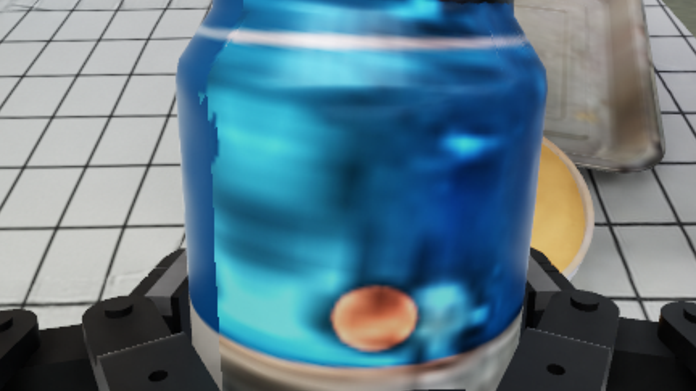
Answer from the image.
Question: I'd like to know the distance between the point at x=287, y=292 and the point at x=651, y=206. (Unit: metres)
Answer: approximately 0.301 metres

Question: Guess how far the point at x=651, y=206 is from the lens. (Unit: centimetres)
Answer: approximately 32.8 centimetres

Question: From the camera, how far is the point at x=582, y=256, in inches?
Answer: approximately 9.3 inches

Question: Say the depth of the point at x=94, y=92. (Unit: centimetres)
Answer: approximately 41.9 centimetres

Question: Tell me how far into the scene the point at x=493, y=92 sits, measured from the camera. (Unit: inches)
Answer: approximately 3.2 inches

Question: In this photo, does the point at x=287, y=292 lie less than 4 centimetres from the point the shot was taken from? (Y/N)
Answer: N

